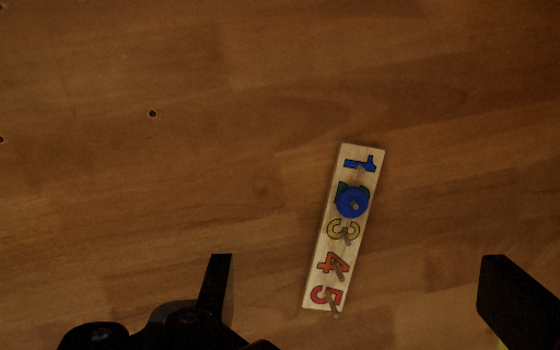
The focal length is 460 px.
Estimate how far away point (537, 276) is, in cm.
63.5
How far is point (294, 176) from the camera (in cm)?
54.3
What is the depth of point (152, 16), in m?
0.472
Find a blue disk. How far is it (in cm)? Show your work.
Position in the image: (343, 202)
Edges: (340, 214), (364, 190)
Size in the image = √((364 - 340)² + (214 - 190)²) = 34 px
Real size ≈ 3.9 cm
Distance = focal length · real size / size in the image = 460 · 3.9 / 34 = 52.8 cm
